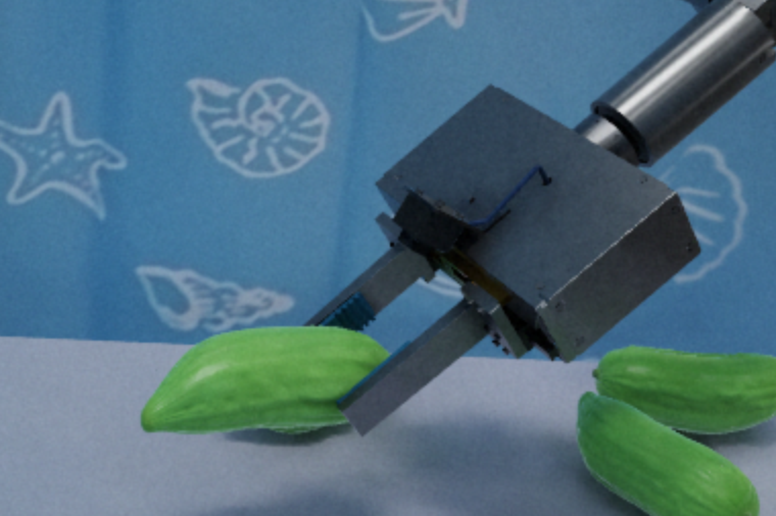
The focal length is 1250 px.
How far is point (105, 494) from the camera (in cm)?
69.2
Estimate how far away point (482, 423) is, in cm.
80.1
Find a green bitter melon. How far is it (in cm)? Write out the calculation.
Location: (315, 357)
Edge pixels: (260, 328), (267, 428)
Apparent span = √((267 − 260)² + (428 − 328)²) = 100 px
Actual span ≈ 4.8 cm
Distance = focal length × actual span ÷ apparent span = 1250 × 4.8 ÷ 100 = 60.0 cm
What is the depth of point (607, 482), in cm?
70.3
